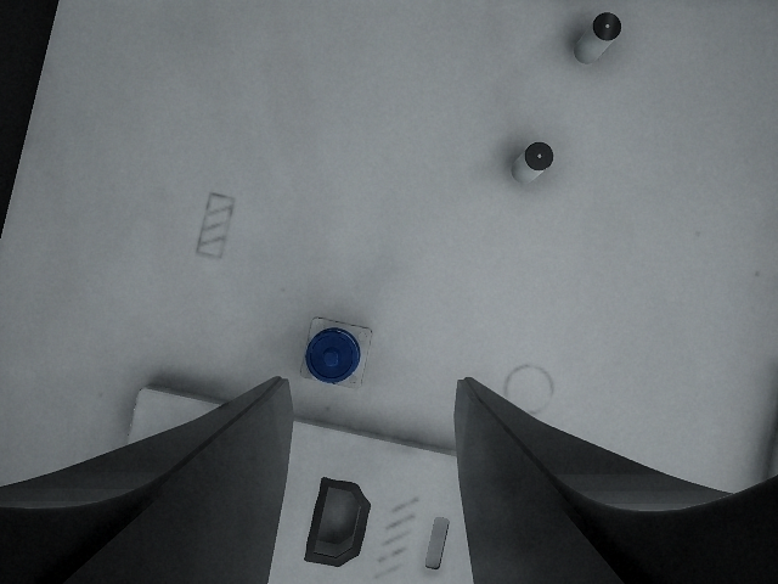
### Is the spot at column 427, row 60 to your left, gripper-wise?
No

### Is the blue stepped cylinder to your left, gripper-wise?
Yes

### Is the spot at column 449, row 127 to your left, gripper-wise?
No

